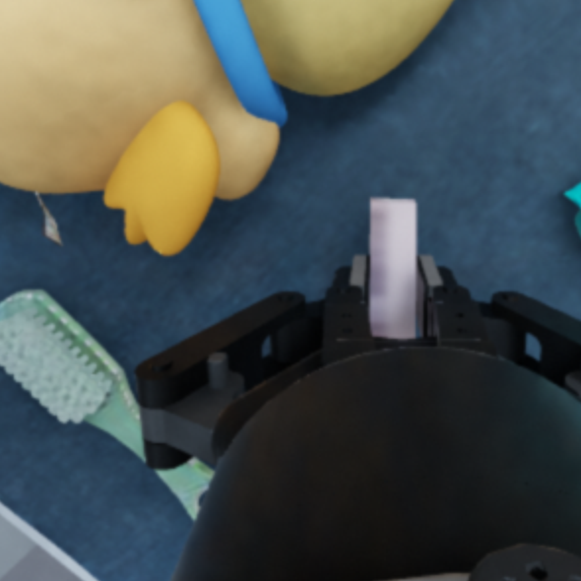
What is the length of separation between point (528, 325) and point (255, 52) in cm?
11.2

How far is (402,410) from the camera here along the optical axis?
0.225 feet

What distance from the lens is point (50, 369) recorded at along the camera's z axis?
27.1 cm

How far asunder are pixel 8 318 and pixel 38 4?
0.178 metres

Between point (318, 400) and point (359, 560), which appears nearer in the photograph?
point (359, 560)

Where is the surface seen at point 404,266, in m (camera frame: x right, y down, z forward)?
(0.046, -0.010, 0.203)

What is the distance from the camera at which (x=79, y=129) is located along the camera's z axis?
15.8cm

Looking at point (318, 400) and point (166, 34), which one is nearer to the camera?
point (318, 400)

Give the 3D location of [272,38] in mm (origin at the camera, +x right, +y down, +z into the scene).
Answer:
(-5, -81, 162)

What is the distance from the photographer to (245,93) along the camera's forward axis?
0.161 meters

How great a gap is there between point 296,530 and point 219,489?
2.4 centimetres

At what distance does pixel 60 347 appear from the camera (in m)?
0.268

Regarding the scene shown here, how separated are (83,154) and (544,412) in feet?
0.486

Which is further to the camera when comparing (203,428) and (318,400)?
(203,428)

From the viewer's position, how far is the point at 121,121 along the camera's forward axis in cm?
15.9

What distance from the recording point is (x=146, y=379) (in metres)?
0.132

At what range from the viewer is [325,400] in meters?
0.077
